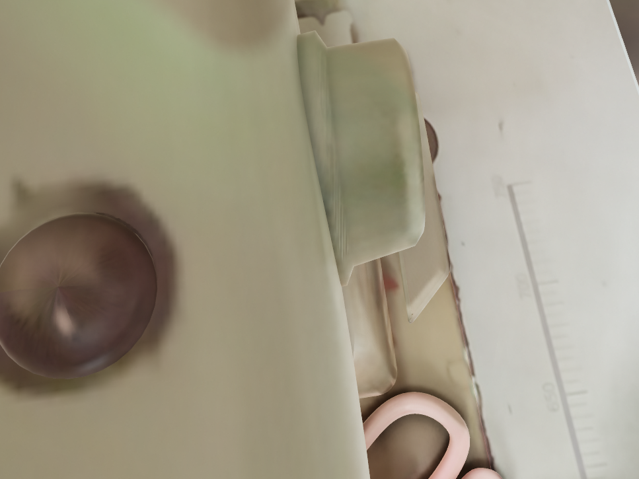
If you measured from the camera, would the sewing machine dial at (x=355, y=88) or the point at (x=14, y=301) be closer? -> the point at (x=14, y=301)
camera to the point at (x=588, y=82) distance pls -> 30.9 centimetres
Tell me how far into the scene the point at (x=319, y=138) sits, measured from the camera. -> 11.9 centimetres
